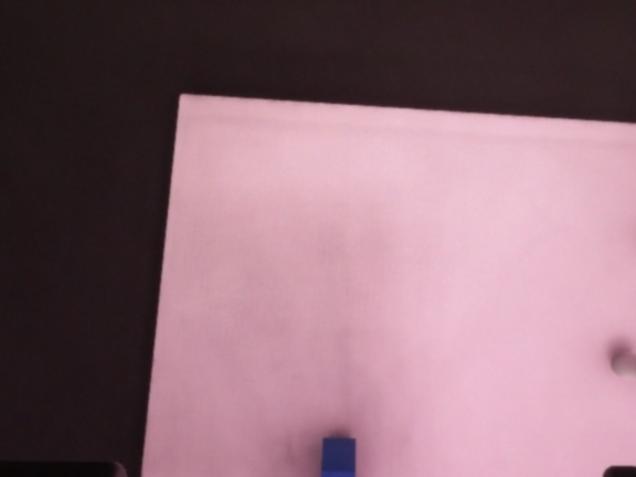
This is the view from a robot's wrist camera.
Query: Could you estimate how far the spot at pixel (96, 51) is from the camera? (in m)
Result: 0.221 meters, roughly.
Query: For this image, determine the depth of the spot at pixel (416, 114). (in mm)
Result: The depth is 208 millimeters.
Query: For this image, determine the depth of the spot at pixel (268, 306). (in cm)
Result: Maybe 20.2 centimeters.
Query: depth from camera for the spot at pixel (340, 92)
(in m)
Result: About 0.216 meters from the camera.
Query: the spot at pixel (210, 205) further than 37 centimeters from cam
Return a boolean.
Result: False
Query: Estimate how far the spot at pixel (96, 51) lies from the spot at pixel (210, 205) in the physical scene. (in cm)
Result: Roughly 6.7 centimeters in a straight line.
